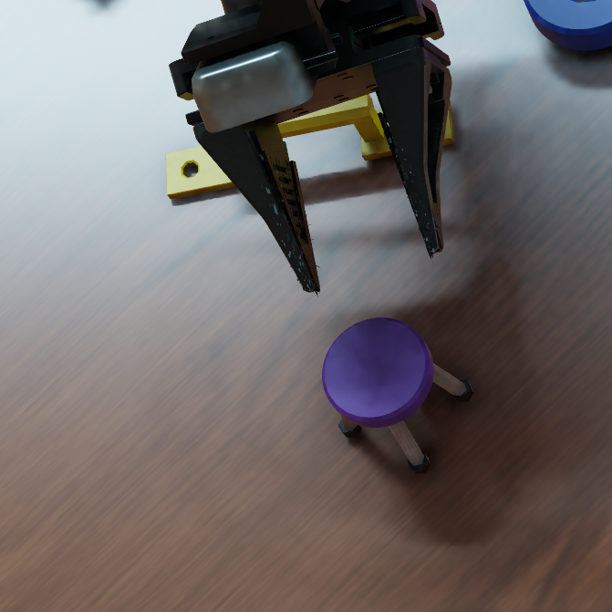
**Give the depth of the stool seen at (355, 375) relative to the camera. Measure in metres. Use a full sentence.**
In camera coordinates, the stool seen at (355, 375) has a depth of 0.963 m.

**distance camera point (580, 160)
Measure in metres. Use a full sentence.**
In camera coordinates, point (580, 160) has a depth of 1.029 m.

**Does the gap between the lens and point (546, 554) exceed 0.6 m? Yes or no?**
Yes.

